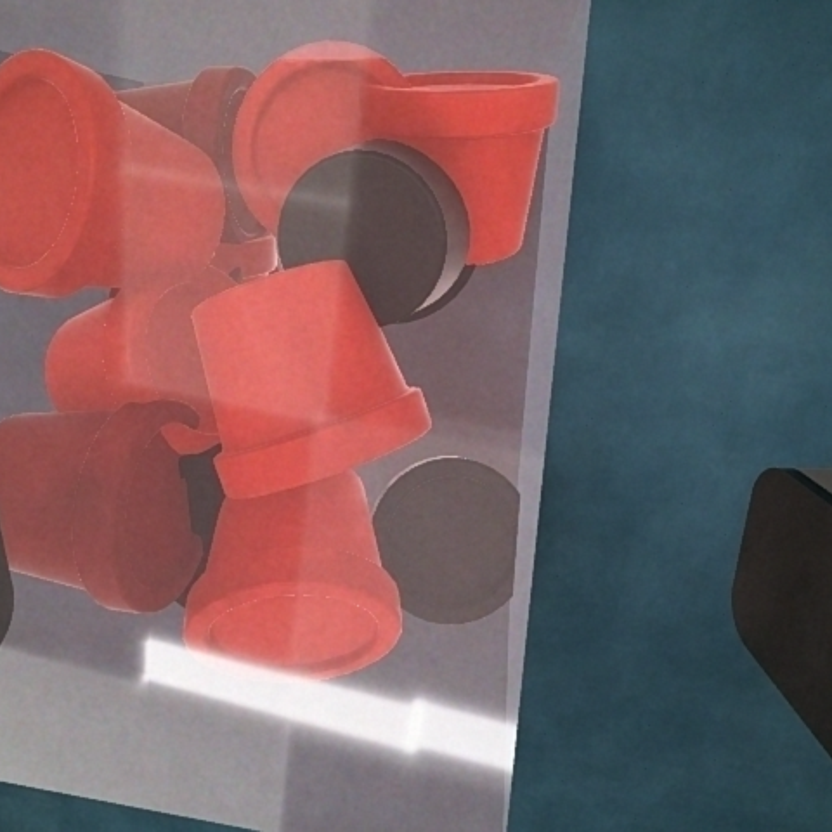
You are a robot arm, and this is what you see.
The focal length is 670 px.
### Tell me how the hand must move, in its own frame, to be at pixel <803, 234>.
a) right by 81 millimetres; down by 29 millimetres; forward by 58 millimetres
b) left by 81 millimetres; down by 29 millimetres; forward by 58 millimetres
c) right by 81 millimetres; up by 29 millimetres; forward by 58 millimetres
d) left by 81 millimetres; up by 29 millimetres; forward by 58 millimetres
c

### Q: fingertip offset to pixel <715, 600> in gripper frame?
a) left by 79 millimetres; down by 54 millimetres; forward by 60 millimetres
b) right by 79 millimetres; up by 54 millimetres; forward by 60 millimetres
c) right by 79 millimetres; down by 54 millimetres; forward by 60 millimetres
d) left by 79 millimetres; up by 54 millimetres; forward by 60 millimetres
c

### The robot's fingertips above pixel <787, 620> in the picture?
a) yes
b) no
a

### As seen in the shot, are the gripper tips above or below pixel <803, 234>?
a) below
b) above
a

